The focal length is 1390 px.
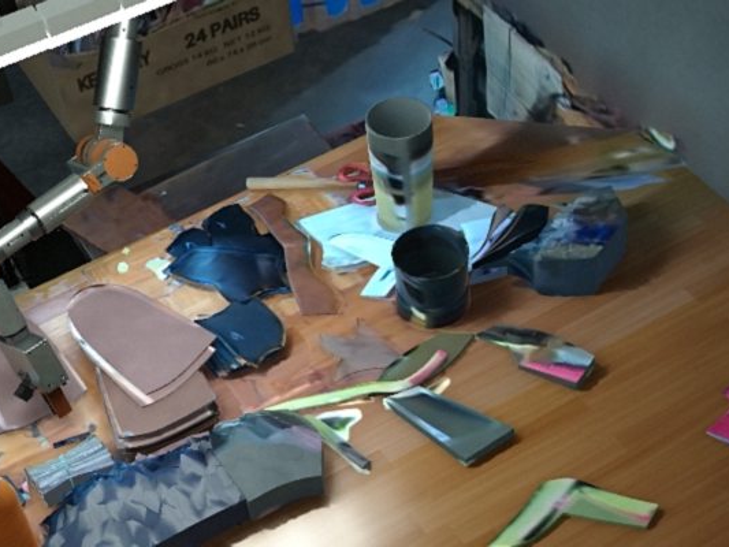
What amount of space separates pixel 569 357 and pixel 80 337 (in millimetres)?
859

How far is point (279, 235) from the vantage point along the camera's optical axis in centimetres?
262.6

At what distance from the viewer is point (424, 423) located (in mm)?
2308

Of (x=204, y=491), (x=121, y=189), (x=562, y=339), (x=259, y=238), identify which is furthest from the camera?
(x=121, y=189)

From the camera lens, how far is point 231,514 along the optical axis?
219.2 cm

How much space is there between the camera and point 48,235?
3254 mm

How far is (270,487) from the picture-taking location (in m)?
2.193

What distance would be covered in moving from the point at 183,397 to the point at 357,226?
518mm

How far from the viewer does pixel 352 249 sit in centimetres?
260.2

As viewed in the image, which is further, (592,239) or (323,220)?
(323,220)

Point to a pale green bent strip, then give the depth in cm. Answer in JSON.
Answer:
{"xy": [571, 503], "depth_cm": 218.9}

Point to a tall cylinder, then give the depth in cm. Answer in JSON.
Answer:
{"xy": [402, 119], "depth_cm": 255.5}

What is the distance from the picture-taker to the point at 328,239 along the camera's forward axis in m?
2.627

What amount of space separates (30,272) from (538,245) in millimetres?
1271

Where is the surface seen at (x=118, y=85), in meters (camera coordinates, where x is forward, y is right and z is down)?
(2.398, -0.427, -0.326)

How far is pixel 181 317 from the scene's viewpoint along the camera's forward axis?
96.88 inches

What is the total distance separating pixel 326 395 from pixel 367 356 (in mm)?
116

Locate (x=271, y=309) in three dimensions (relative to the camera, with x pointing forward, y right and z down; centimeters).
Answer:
(249.6, -16.8, 6.5)

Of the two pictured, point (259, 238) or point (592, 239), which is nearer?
point (592, 239)

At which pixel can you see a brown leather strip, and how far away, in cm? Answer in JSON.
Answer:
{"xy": [281, 227], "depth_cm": 264.5}
